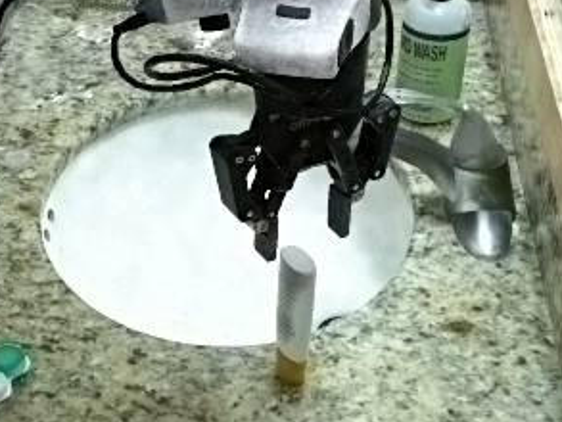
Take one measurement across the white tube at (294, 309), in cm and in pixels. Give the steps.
Actual span ~ 9.1 cm
Edges: (291, 360), (298, 247)
Span in the image = sqrt((298 - 291)**2 + (360 - 247)**2) = 113 px
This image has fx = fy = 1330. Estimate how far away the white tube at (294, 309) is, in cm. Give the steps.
Distance from the camera = focal length * actual span / span in the image = 1330 * 9.1 / 113 = 107.1 cm
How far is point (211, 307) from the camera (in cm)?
134.7
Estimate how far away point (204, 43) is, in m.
1.48
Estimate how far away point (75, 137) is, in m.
1.32
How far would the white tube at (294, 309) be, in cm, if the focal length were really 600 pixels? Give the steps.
Distance from the camera = focal length * actual span / span in the image = 600 * 9.1 / 113 = 48.3 cm
